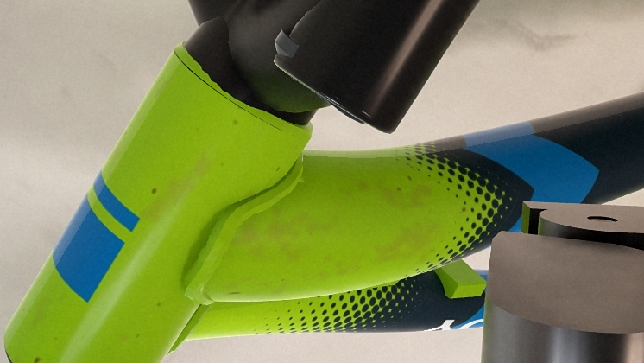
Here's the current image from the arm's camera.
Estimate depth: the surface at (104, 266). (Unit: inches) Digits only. 9
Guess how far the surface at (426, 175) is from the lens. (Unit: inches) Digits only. 11
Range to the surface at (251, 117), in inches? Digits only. 8
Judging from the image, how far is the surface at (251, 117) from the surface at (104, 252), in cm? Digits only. 6
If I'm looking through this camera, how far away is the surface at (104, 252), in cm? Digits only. 22
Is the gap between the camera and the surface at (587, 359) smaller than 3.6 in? yes
